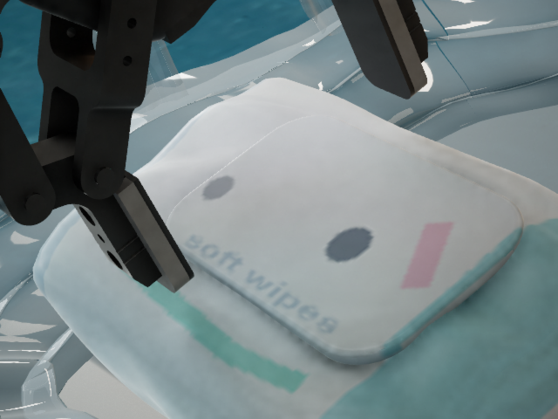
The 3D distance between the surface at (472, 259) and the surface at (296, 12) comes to 0.35 metres.
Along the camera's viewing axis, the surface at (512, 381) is 0.34 metres out.
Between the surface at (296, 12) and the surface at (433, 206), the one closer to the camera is the surface at (433, 206).
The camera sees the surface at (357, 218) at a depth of 0.39 metres.
